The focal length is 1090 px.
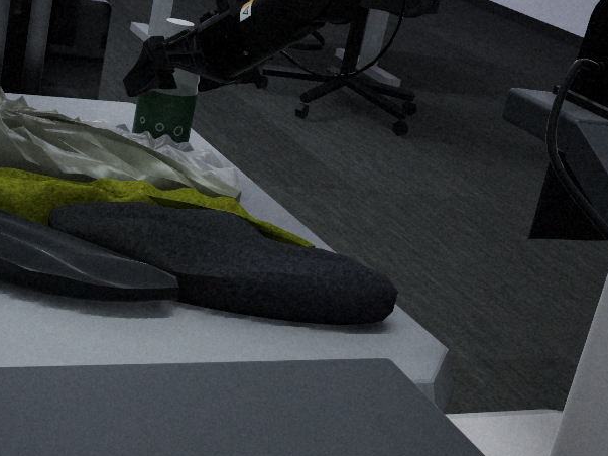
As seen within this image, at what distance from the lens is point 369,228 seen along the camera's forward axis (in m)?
2.907

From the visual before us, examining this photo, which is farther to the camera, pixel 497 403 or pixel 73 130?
pixel 497 403

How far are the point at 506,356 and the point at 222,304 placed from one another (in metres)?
1.534

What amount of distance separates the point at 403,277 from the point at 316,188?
602mm

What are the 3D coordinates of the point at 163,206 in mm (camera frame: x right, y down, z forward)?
(-127, -20, 990)

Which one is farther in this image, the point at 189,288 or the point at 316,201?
the point at 316,201

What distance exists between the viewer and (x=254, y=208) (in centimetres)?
114.4

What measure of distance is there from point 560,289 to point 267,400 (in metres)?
2.312

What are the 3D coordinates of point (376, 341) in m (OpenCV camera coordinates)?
(0.060, 0.093, 0.900)

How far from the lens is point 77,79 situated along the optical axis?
148.4 cm

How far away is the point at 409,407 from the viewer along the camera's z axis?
59.8 cm

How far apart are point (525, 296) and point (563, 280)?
211 millimetres

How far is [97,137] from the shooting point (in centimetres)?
105.8

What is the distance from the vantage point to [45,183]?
0.958 m

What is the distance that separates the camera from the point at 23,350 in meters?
0.762

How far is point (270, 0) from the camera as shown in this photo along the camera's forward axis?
1.050 metres

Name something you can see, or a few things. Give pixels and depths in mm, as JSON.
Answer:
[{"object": "dark grey cloth", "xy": [243, 258], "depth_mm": 902}]

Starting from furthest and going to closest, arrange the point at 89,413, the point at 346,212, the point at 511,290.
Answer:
the point at 346,212
the point at 511,290
the point at 89,413
